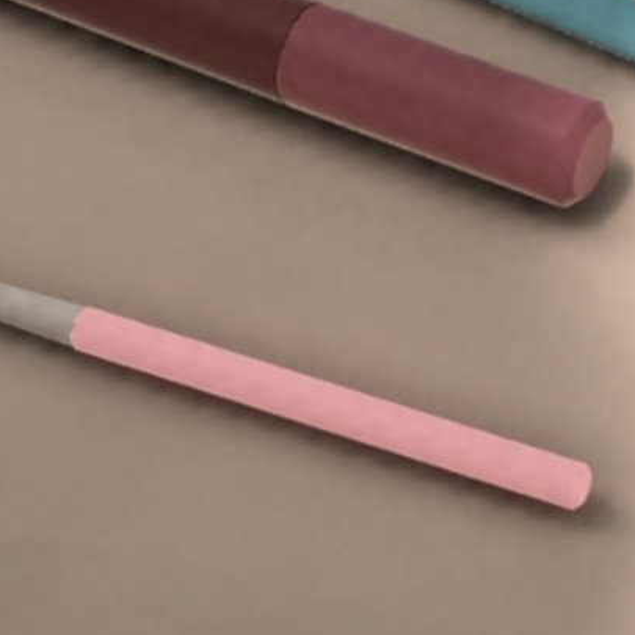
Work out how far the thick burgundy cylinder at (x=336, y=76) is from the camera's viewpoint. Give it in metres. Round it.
Close to 0.40 meters.
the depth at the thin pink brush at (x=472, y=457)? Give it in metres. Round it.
I'd say 0.37 meters.
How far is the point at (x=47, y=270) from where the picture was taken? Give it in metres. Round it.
That's 0.40 meters.
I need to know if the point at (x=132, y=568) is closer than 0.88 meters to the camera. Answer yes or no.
yes
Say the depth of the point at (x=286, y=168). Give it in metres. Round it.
I'd say 0.41 meters.
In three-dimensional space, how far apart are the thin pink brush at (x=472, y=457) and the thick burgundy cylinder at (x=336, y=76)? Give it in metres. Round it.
The distance is about 0.06 meters.
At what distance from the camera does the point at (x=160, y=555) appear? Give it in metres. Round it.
The camera is 0.37 meters from the point at (x=160, y=555).
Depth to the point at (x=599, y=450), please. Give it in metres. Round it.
The camera is 0.37 meters from the point at (x=599, y=450).
